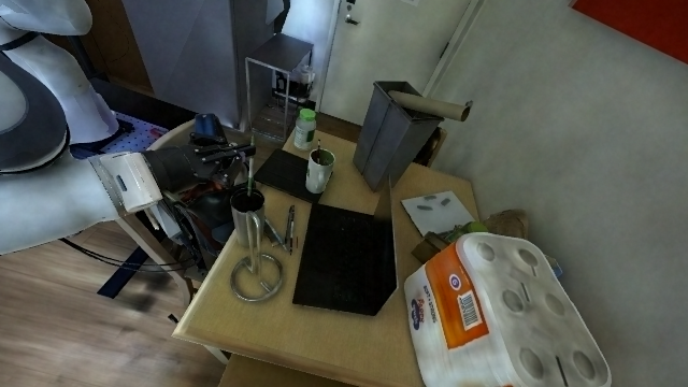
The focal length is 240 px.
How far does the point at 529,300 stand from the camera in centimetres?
49.2

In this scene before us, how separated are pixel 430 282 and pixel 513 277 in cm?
18.0

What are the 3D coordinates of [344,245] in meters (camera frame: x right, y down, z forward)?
(0.002, 0.168, 0.782)

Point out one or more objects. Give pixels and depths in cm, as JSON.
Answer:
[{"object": "white mug", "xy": [318, 173], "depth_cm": 78.5}, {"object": "metal paper towel holder", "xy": [247, 215], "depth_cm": 44.3}, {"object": "side table", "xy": [292, 51], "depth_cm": 198.1}, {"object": "tan roll", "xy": [442, 105], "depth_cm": 72.8}, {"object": "black tablet case", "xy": [287, 173], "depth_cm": 91.9}, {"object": "black laptop", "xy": [335, 275], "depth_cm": 71.2}]

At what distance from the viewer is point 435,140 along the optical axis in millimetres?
1268

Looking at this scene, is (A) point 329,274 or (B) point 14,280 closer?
(A) point 329,274

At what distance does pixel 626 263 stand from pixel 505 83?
0.96 meters

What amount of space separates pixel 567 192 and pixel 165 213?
0.98 meters

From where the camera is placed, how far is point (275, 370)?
2.048 ft

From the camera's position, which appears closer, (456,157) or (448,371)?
(448,371)

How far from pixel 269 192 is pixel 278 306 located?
38.3 centimetres

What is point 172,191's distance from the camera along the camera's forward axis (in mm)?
372

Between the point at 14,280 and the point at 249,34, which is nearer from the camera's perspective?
the point at 14,280

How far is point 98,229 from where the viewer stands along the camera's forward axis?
135.8 centimetres

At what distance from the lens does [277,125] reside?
233.7 cm

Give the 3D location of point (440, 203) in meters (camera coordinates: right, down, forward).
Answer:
(0.409, 0.043, 1.034)

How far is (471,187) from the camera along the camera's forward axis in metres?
1.18

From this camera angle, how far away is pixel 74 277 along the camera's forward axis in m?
1.19
